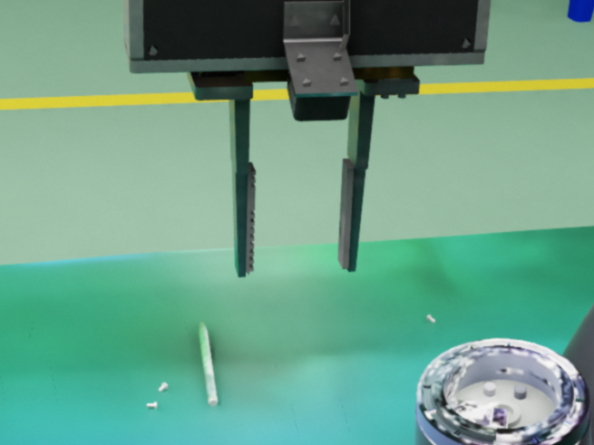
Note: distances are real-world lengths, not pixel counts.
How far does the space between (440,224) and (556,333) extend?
1.625m

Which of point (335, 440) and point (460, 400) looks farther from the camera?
point (335, 440)

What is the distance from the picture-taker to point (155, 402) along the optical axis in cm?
63.4

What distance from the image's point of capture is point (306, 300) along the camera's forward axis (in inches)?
28.60

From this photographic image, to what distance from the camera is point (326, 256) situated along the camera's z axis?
769 millimetres

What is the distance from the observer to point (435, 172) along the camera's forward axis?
8.226ft

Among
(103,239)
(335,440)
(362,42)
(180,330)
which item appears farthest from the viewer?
(103,239)

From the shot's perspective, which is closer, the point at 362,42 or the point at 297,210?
the point at 362,42

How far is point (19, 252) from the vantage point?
216.1cm

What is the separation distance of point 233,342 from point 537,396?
210mm

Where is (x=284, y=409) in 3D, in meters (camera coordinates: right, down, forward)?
(-0.006, 0.091, 0.641)

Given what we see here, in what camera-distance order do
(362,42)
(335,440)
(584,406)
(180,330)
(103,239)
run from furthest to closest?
(103,239), (180,330), (335,440), (362,42), (584,406)

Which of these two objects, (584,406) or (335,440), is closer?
(584,406)

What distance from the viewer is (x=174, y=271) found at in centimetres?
74.3

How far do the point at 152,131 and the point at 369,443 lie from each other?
2004 mm

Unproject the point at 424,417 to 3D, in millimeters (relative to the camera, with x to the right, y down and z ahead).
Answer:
(49, 74, 499)

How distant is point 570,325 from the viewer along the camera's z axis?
2.369ft

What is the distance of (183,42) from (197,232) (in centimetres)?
169.8

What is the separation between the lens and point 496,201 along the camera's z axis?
2.422 meters

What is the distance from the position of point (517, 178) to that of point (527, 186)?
34 millimetres

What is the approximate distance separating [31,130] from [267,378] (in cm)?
197.1

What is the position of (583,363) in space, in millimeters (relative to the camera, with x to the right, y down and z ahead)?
(127, 63, 585)

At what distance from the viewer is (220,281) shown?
73.7 cm
